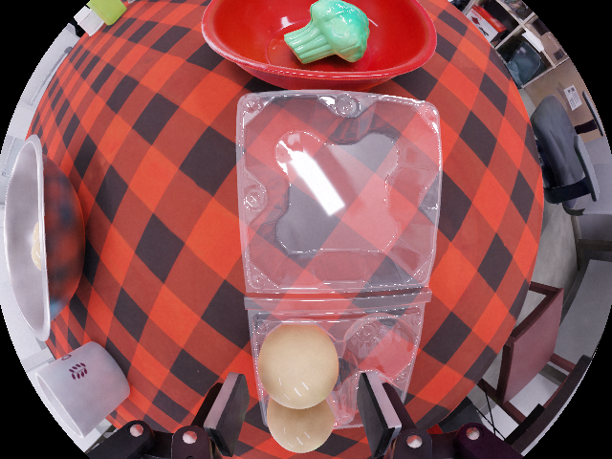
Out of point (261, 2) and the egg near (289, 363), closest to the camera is the egg near (289, 363).
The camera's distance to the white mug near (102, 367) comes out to 12 centimeters.
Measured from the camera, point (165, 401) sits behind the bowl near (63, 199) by 5 centimeters.
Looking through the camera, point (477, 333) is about 14 centimeters away.
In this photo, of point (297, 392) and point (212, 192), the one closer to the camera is point (297, 392).
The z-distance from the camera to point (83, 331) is 14 centimeters.
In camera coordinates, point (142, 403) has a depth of 15 centimeters.
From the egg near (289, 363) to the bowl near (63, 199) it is 21 centimeters.
